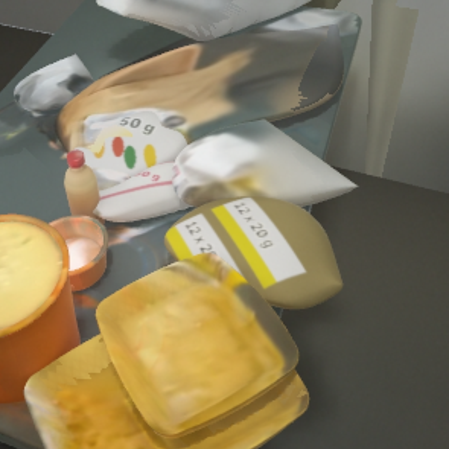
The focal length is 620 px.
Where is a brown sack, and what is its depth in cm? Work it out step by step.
Location: (282, 87)
Endpoints: (54, 130), (342, 53)
Size in pixels = √((342 − 54)² + (130 − 53)²) = 298 px
Real size ≈ 62.5 cm
Distance from the camera = focal length × real size ÷ size in pixels = 620 × 62.5 ÷ 298 = 130.0 cm
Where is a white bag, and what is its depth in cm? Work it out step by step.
Location: (200, 181)
Endpoints: (173, 163), (326, 163)
Size in pixels = 326 − 173 = 153 px
Real size ≈ 26.5 cm
Distance from the camera = focal length × real size ÷ size in pixels = 620 × 26.5 ÷ 153 = 107.4 cm
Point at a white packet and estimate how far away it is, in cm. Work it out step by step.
Location: (149, 187)
Endpoints: (92, 212), (173, 185)
Size in pixels = √((173 − 92)² + (212 − 185)²) = 85 px
Real size ≈ 14.5 cm
Distance from the camera = focal length × real size ÷ size in pixels = 620 × 14.5 ÷ 85 = 105.8 cm
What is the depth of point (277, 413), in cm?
75.9
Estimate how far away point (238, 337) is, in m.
0.81
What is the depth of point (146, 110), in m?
1.20
